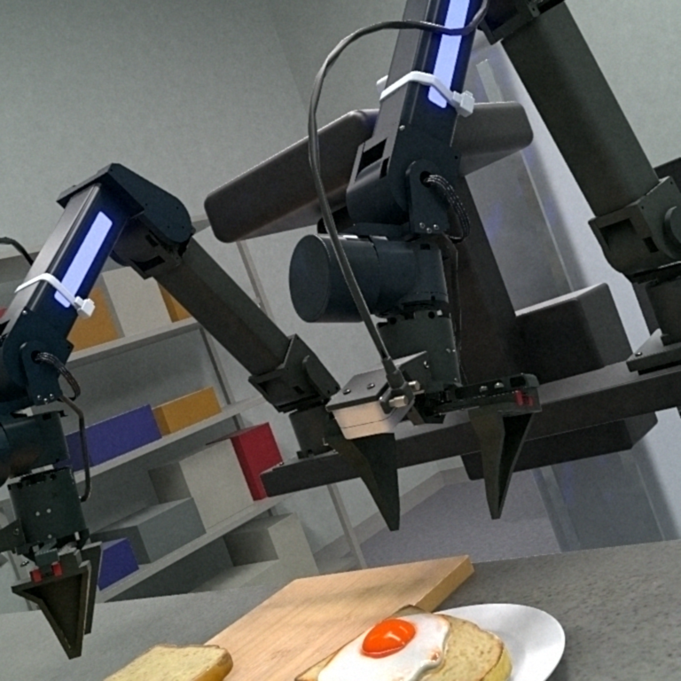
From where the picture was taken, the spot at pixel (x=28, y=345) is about 78.2cm away.
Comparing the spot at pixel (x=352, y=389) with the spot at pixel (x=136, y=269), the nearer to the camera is the spot at pixel (x=352, y=389).
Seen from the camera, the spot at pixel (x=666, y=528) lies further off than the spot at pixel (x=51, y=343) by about 28.1cm.
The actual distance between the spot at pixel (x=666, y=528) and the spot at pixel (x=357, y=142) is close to 65.3cm.
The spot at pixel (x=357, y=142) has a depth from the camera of 73.7cm.
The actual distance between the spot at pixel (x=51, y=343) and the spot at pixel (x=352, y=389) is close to 33.7cm.
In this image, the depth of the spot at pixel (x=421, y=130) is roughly 67.7cm.
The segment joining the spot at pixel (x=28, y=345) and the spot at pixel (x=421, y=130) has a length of 38.6cm.
